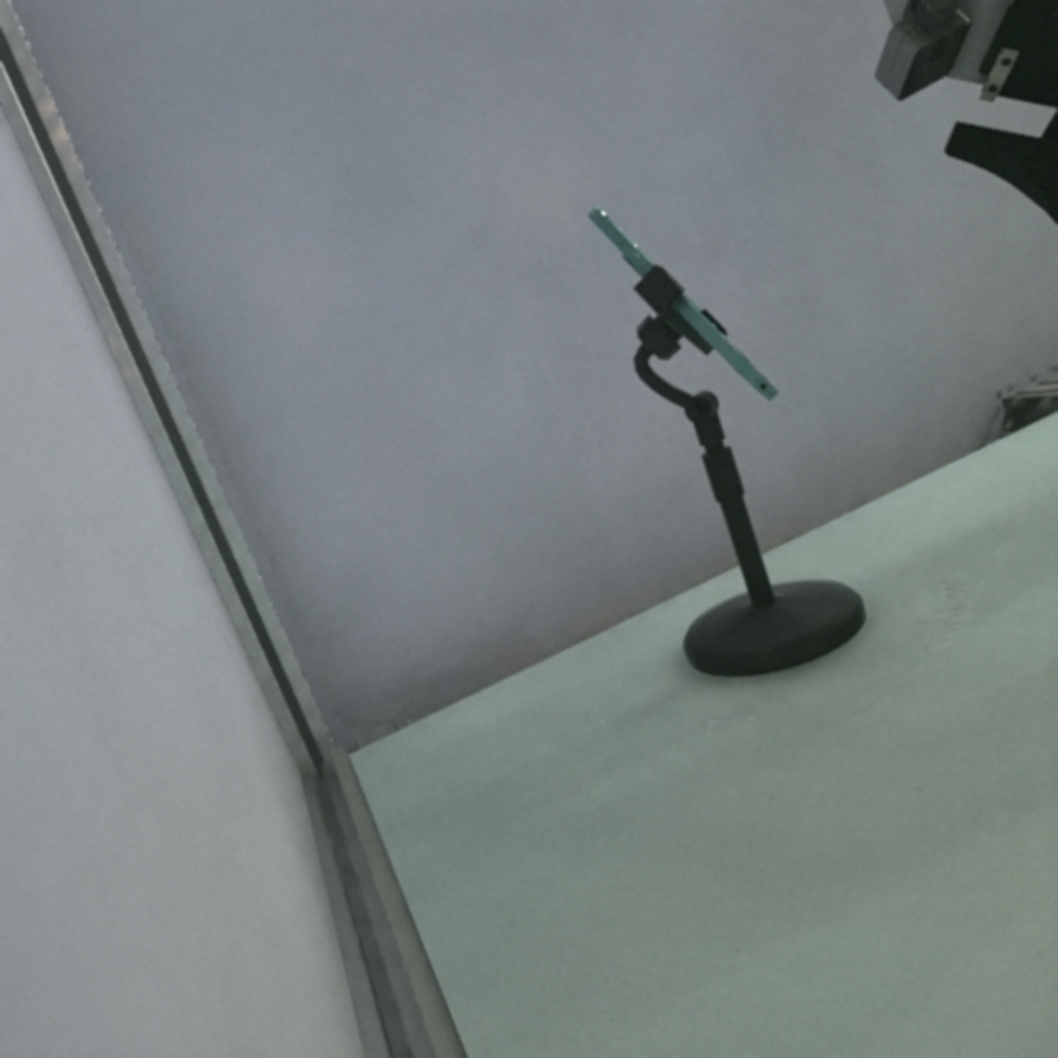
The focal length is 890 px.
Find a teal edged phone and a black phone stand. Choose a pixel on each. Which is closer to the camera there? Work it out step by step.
Teal edged phone: at (713, 336), depth ≈ 47.5 cm
Black phone stand: at (792, 624), depth ≈ 52.5 cm
Comparison: 47.5 < 52.5
Closer: teal edged phone
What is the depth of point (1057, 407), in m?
0.817
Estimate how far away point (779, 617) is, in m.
0.535
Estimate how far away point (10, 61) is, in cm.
56.6
